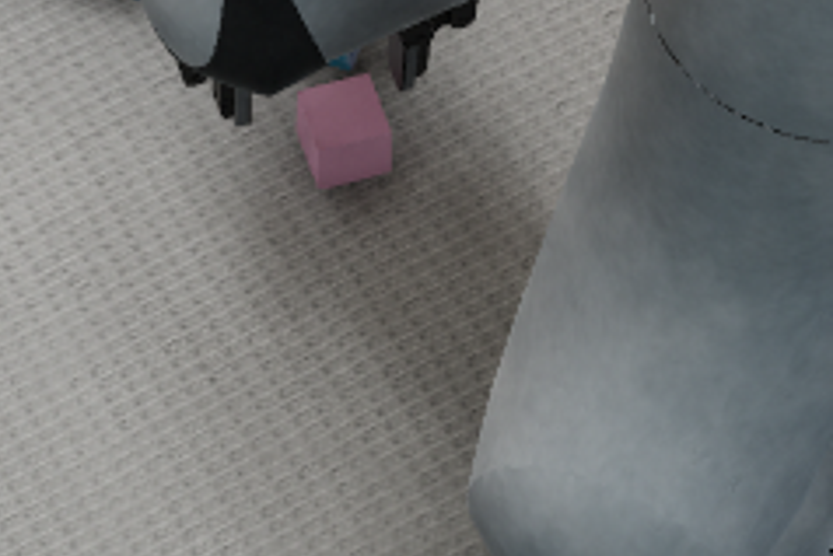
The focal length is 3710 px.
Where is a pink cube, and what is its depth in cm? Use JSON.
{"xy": [330, 145], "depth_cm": 169.1}
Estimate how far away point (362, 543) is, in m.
1.617
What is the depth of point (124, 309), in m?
1.695
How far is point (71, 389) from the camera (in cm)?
167.5
